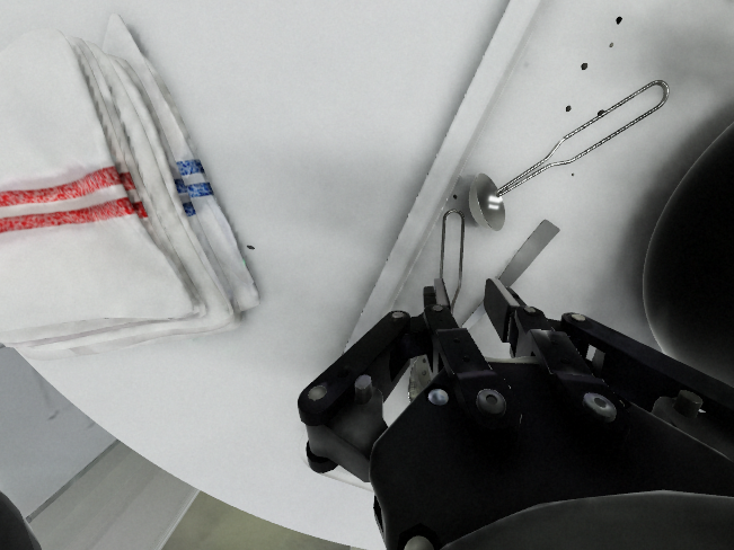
Query: what in-plane offset gets the end effector aligned with the small steel utensil at (x=488, y=197) in the wrist cam view
A: 1.7cm to the right and 5.8cm up
B: 1.7cm to the right and 5.8cm down
Result: A
Query: what in-plane offset gets the end effector aligned with the metal utensil at (x=546, y=231) in the wrist cam view
A: 5.8cm to the right and 3.5cm down
B: 5.8cm to the left and 3.5cm up
C: 5.8cm to the left and 3.5cm down
D: 5.8cm to the right and 3.5cm up
Result: D
Query: what in-plane offset gets the end effector aligned with the spot at (x=329, y=126) in the wrist cam view
A: 8.7cm to the right and 10.2cm down
B: 8.7cm to the left and 10.2cm down
C: 8.7cm to the right and 10.2cm up
D: 8.7cm to the left and 10.2cm up
Result: D
Query: what in-plane offset gets the end effector aligned with the spot at (x=139, y=17) in the wrist cam view
A: 19.4cm to the left and 15.9cm up
B: 19.4cm to the right and 15.9cm up
C: 19.4cm to the right and 15.9cm down
D: 19.4cm to the left and 15.9cm down
Result: A
